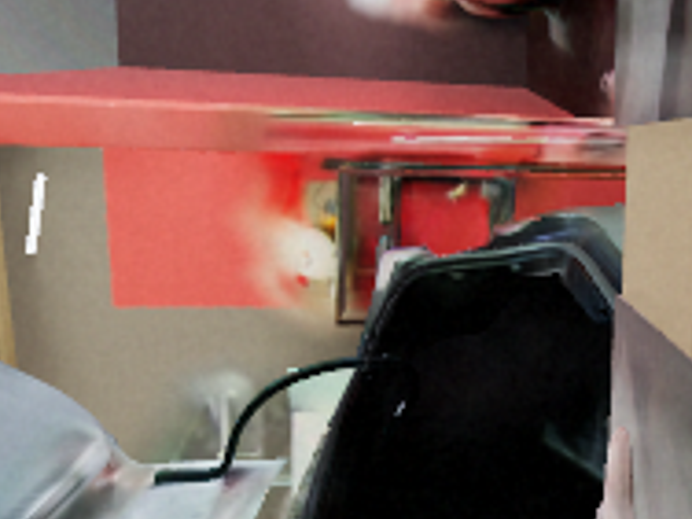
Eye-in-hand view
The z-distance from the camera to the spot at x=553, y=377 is 1.6 metres.
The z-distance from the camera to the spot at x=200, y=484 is 1.7 metres.
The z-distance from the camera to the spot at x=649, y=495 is 0.2 metres.
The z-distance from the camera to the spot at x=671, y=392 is 0.2 metres.
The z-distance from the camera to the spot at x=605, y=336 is 1.6 metres.
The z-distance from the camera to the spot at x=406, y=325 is 1.6 metres.
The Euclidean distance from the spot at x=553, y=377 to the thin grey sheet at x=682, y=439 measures 1.5 metres.
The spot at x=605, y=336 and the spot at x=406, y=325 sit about 0.5 metres from each other.
